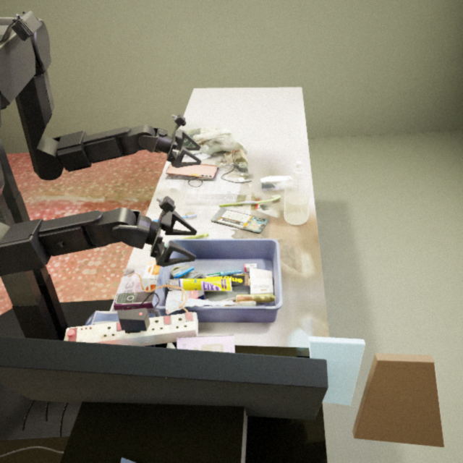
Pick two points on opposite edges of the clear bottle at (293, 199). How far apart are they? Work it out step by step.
Physical size ≈ 7.1 cm
Edge pixels: (284, 199), (309, 200)
Size in the image = √((309 - 284)² + (200 - 199)²) = 25 px
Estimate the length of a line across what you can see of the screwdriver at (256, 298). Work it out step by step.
Physical size ≈ 11.2 cm
Edge pixels: (228, 298), (274, 298)
Size in the image = 274 - 228 = 46 px
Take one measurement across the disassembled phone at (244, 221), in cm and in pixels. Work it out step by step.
Physical size ≈ 16.1 cm
Edge pixels: (214, 214), (264, 226)
Size in the image = √((264 - 214)² + (226 - 214)²) = 51 px
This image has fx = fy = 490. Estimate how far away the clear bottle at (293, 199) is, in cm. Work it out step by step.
Distance from the camera = focal length × physical size / size in the image = 490 × 7.1 / 25 = 139.2 cm
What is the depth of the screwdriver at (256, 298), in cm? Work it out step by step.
Distance from the camera = focal length × physical size / size in the image = 490 × 11.2 / 46 = 119.3 cm
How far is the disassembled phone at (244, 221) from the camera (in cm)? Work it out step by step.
Distance from the camera = focal length × physical size / size in the image = 490 × 16.1 / 51 = 154.7 cm
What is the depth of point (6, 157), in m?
1.346
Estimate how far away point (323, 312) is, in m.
1.143
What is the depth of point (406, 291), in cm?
233.8
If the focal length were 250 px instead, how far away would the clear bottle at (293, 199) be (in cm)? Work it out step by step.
Distance from the camera = focal length × physical size / size in the image = 250 × 7.1 / 25 = 71.0 cm
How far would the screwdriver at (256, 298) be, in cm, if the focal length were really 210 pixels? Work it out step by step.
Distance from the camera = focal length × physical size / size in the image = 210 × 11.2 / 46 = 51.1 cm
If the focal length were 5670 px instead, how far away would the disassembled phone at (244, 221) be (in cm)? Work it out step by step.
Distance from the camera = focal length × physical size / size in the image = 5670 × 16.1 / 51 = 1789.9 cm
